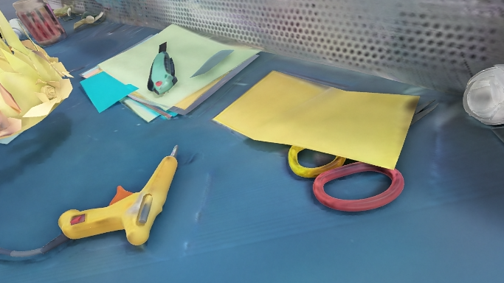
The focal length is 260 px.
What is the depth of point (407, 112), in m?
0.303
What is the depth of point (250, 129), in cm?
33.3
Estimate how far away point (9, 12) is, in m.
1.312
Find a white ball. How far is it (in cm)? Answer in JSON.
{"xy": [487, 102], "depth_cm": 27.1}
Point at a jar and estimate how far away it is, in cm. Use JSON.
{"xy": [50, 29], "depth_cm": 75.4}
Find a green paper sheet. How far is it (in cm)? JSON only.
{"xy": [128, 64], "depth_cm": 54.4}
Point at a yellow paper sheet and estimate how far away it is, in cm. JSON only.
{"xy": [295, 123], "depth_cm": 31.7}
